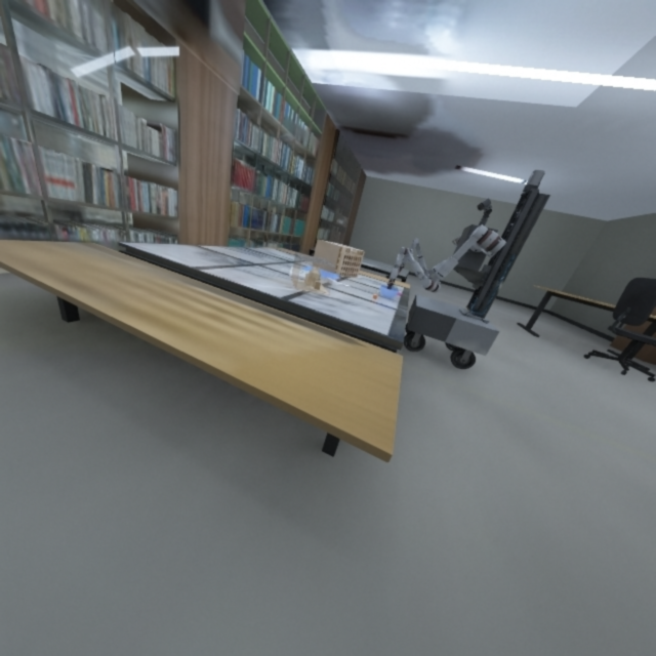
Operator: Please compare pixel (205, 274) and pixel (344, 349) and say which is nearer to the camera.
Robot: Pixel (344, 349)
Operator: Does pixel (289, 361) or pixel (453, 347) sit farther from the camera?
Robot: Pixel (453, 347)
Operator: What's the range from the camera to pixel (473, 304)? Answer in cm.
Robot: Approximately 171.3 cm
